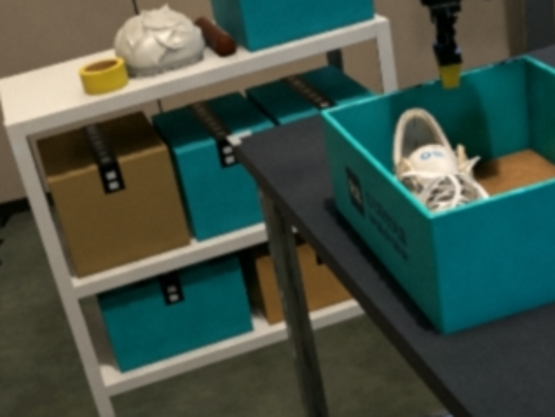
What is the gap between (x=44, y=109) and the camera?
218.8 cm

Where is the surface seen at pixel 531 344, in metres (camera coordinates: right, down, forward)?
(0.258, 0.139, 1.011)

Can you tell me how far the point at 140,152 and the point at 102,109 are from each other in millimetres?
157

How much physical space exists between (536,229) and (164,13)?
58.61 inches

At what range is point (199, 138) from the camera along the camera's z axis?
2361 millimetres

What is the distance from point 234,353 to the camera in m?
2.52

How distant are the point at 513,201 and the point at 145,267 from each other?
4.795 ft

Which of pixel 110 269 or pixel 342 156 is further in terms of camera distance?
pixel 110 269

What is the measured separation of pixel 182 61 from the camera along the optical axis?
2.27 metres

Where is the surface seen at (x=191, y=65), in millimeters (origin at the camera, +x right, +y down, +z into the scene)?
(-198, -327, 2279)

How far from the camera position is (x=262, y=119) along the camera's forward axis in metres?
2.40

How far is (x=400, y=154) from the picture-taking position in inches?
50.03

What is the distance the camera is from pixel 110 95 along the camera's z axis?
7.181 ft

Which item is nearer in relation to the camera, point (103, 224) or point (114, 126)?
point (103, 224)

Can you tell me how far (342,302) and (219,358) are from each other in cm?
35.9

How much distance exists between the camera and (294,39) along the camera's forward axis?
90.21 inches

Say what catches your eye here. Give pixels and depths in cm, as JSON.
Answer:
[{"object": "tape roll", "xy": [98, 72], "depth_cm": 218.4}, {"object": "rack", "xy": [60, 100], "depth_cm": 222.5}]

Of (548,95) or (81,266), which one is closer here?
(548,95)
